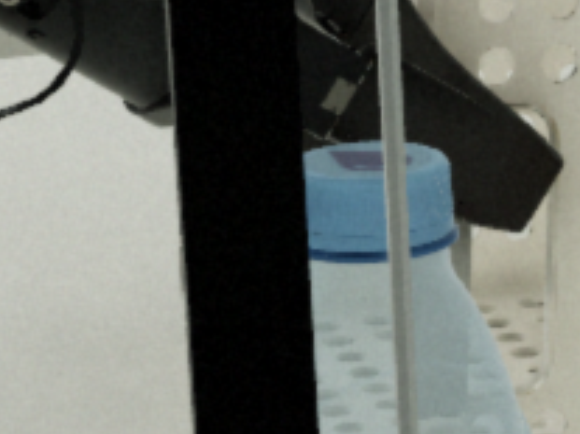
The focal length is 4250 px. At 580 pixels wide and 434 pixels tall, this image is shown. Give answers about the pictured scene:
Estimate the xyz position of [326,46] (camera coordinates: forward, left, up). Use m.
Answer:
(0.900, -0.008, 0.036)

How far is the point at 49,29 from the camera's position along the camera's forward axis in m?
0.940

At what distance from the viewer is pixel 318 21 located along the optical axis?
0.950m

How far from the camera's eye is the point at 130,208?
138.7 cm

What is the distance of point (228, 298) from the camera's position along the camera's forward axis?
437 mm

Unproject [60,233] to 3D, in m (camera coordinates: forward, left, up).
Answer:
(1.362, 0.074, -0.005)

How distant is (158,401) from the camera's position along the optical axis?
118.6 centimetres

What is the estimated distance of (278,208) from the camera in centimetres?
43.5

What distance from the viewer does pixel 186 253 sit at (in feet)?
1.425

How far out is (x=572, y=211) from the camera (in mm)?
1004

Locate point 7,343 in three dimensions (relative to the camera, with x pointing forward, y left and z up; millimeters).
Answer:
(1249, 83, -37)

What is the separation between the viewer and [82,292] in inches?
51.01
